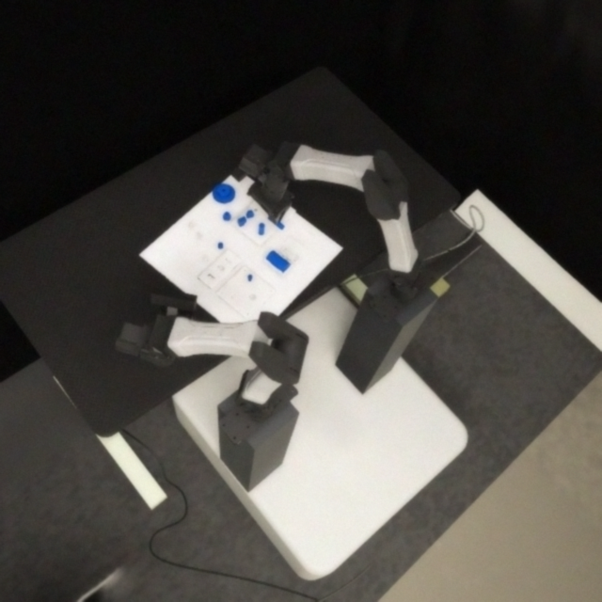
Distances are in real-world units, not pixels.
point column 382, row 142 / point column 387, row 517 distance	1.16 meters
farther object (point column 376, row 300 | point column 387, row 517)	point column 387, row 517
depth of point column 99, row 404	1.52 meters
